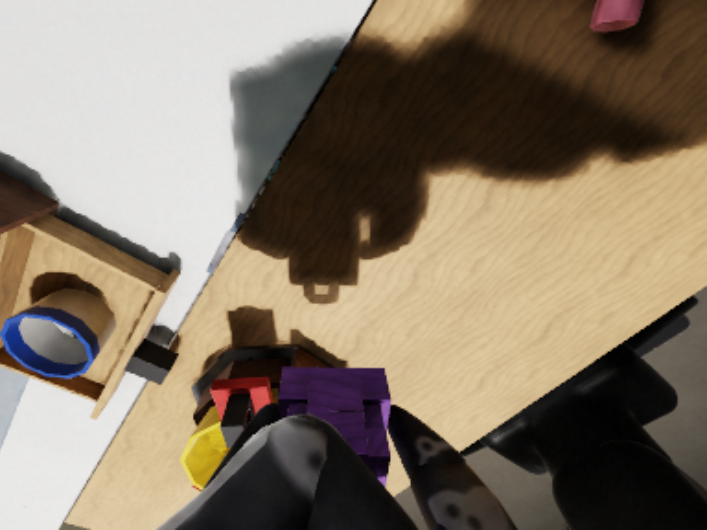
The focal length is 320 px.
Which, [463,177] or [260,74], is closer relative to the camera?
[260,74]

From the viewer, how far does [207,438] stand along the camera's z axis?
0.227 meters

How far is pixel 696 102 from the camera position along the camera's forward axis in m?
0.175

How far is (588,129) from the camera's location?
0.579 ft

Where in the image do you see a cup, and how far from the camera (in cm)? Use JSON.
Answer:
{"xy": [41, 332], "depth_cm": 18.3}

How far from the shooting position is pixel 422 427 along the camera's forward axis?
0.123 metres

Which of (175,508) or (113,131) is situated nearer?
(113,131)

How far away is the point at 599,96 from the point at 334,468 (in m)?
0.205

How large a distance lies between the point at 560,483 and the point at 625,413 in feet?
0.414

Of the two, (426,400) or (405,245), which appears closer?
(405,245)

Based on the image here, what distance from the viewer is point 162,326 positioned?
0.215m

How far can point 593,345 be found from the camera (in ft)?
0.826

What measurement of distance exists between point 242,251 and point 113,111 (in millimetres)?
95

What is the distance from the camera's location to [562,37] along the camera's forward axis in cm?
15.5

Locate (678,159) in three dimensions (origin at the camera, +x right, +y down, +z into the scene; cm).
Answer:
(17.1, -5.7, 18.9)

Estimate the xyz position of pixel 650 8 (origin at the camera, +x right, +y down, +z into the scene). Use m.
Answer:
(0.129, -0.113, 0.154)

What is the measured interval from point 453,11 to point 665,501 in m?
0.444

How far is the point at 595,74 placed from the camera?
0.539ft
